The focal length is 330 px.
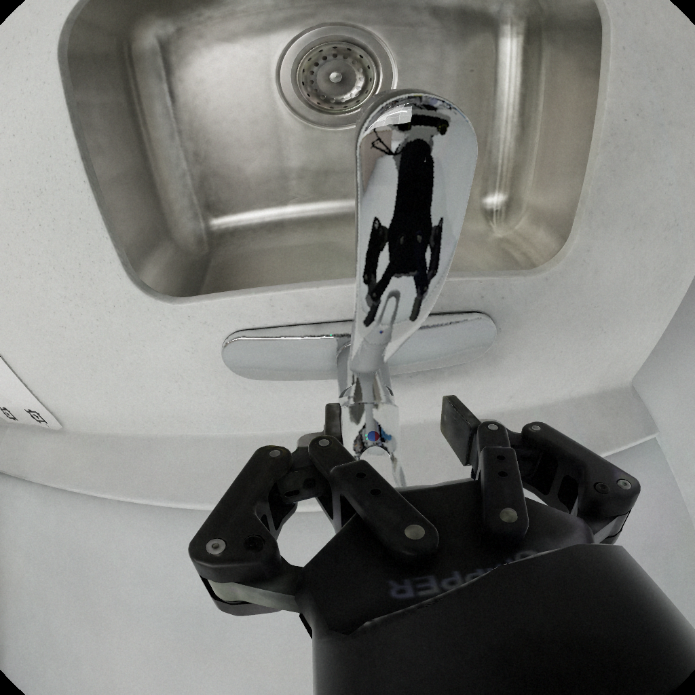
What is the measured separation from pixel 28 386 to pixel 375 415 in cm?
49.3

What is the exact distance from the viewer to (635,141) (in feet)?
0.497

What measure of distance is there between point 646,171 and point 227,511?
364mm

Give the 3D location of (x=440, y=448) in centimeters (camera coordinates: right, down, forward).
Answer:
(10.8, 11.8, 35.9)

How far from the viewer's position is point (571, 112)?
184mm

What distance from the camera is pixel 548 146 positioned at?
0.235 meters

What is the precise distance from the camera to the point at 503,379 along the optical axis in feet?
1.140

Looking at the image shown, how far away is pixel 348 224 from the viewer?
0.344 m

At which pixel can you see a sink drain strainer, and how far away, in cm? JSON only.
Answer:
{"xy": [340, 83], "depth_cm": 27.1}

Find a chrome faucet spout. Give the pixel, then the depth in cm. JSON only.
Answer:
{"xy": [406, 227], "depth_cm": 6.5}

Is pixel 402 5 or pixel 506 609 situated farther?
pixel 402 5

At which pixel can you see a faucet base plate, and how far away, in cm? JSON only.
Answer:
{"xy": [310, 359], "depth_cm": 27.7}

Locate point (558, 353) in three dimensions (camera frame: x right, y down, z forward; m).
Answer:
(0.244, 0.007, 0.323)

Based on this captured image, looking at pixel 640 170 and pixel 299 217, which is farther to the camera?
pixel 299 217

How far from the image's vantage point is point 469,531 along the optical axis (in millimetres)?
73

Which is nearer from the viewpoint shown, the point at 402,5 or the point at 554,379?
the point at 402,5

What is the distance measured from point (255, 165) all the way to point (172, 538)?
43.3 cm

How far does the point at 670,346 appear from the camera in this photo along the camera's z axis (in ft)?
1.153

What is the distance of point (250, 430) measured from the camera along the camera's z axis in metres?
0.387

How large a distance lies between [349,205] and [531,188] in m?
0.207
